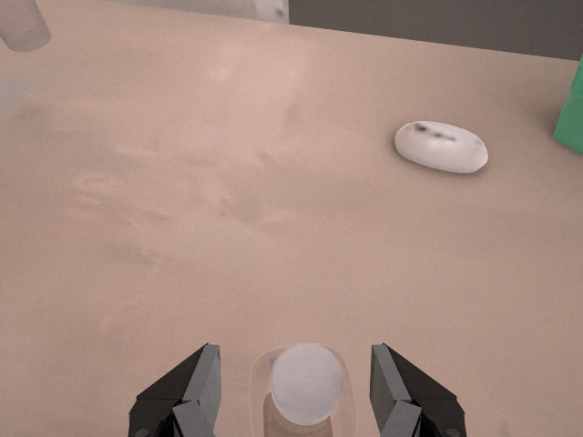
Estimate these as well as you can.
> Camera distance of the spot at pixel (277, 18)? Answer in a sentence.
In this image, the depth of the spot at pixel (277, 18) is roughly 82.0cm.
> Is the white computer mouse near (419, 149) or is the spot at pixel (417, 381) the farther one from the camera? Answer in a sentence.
Between the white computer mouse near (419, 149) and the spot at pixel (417, 381), the more distant from the lens is the white computer mouse near (419, 149).
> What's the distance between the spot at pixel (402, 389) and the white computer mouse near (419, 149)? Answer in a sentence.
The estimated distance from the white computer mouse near (419, 149) to the spot at pixel (402, 389) is 40.8cm.
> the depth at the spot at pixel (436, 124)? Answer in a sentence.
By my estimate, the spot at pixel (436, 124) is 50.5cm from the camera.
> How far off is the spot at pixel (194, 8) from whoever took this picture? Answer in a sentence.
The estimated depth of the spot at pixel (194, 8) from the camera is 86.4cm.
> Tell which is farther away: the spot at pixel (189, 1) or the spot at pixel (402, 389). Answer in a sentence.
Comparing the spot at pixel (189, 1) with the spot at pixel (402, 389), the object at greater depth is the spot at pixel (189, 1).
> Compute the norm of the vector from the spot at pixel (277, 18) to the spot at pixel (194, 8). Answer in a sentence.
The spot at pixel (277, 18) and the spot at pixel (194, 8) are 20.1cm apart.
